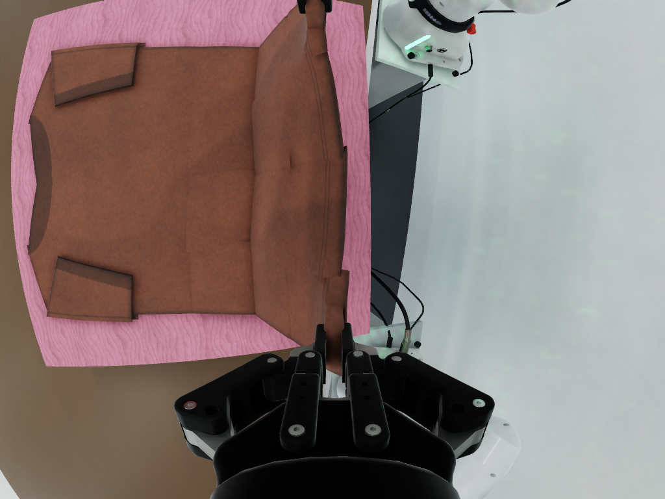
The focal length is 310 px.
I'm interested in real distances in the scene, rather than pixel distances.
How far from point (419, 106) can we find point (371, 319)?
1.025 metres

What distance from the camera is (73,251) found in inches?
9.77

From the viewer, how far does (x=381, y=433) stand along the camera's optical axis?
8.7 cm

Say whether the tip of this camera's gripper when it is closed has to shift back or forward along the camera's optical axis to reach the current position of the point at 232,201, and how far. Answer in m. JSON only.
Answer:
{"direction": "forward", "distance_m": 0.109}

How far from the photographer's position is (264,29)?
28.5 cm

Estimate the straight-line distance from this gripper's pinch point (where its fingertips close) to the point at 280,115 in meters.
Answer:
0.186

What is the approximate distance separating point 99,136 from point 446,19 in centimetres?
57.4

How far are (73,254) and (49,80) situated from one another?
0.677ft

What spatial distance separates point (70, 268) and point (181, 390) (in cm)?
27.4

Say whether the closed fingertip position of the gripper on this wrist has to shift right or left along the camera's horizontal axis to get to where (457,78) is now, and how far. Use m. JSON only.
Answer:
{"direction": "right", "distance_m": 0.303}

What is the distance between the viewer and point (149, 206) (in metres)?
0.275

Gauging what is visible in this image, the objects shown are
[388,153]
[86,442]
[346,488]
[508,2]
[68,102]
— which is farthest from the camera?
[388,153]

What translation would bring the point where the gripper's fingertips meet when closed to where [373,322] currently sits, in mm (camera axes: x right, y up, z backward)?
(107, -135, -590)

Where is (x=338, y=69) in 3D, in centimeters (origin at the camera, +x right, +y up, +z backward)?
(0.7, 21.6, -32.4)

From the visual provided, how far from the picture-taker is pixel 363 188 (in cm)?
36.1

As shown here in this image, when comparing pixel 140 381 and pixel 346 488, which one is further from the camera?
pixel 140 381

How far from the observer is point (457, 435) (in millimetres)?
96

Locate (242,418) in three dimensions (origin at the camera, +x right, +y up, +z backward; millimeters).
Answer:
(-41, -77, -121)

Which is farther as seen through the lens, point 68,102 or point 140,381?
point 140,381

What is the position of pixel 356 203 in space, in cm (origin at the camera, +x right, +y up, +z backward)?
(2.9, 5.5, -36.1)

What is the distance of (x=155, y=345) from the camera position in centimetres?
30.2

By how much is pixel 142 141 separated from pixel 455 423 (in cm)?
34.2

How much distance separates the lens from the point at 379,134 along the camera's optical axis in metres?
1.243

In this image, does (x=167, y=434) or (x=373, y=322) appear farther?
(x=373, y=322)

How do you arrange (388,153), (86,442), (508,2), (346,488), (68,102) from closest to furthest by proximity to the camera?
(346,488), (68,102), (508,2), (86,442), (388,153)

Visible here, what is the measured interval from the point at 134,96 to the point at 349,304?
1.157ft

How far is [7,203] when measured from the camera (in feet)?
0.890
